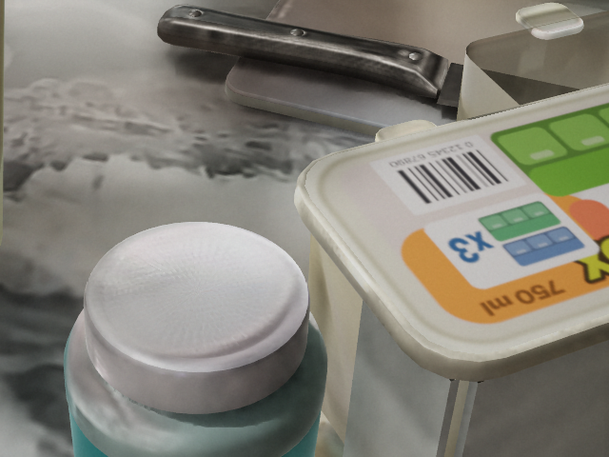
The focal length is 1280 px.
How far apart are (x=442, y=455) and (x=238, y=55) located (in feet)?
0.855

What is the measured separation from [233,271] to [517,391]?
73 millimetres

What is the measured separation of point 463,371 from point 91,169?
0.749 ft

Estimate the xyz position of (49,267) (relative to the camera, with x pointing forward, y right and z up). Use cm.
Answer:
(43.6, -8.7, -1.3)

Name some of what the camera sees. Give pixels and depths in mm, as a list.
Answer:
- kitchen knife (254, 38): 525 mm

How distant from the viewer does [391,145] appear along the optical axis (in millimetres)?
350

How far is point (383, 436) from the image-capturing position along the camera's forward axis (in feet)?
1.098

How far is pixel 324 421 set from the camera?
38.4cm

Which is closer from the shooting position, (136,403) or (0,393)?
(136,403)

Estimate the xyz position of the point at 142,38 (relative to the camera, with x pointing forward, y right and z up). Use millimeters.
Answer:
(553, -70, 82)

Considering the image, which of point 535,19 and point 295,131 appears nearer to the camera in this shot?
point 535,19

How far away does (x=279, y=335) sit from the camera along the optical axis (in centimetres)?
28.9

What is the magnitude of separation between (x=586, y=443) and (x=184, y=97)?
0.813 feet

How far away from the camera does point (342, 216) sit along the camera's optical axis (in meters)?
0.324

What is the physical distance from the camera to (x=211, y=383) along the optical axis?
0.924 feet

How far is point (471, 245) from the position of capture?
31.9cm

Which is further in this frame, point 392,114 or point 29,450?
point 392,114

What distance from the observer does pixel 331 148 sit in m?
0.500
